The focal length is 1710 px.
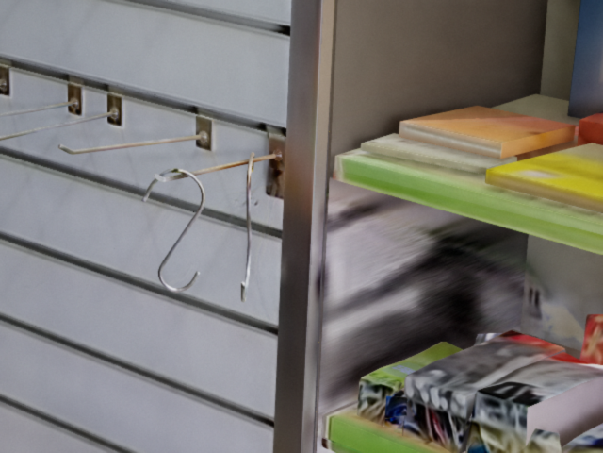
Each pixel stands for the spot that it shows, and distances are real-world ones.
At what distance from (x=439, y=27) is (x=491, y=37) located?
10.0 cm

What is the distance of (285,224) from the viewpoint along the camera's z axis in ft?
5.511

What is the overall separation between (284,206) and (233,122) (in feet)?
0.330

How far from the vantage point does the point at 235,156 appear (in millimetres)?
1709

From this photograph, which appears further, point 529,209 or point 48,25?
point 48,25

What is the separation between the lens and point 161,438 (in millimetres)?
1868

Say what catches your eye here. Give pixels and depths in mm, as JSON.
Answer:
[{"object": "pale flat stationery", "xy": [427, 150], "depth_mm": 1635}, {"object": "yellow stationery pack", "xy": [585, 191], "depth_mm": 1502}]

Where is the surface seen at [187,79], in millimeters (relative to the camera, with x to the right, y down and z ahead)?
(-115, -148, 1729)

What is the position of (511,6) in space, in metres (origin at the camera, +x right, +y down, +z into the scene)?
(0.225, -0.236, 1.837)

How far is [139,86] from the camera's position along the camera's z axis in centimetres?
177.6

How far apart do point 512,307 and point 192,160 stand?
1.496ft

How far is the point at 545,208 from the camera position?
150.8 centimetres

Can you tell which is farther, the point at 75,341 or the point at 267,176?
the point at 75,341

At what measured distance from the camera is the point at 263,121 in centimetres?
167.5

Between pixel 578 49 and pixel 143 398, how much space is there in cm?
59.9

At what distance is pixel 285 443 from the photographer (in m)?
1.744

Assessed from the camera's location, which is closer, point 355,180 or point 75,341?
point 355,180

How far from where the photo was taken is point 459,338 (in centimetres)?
191.0
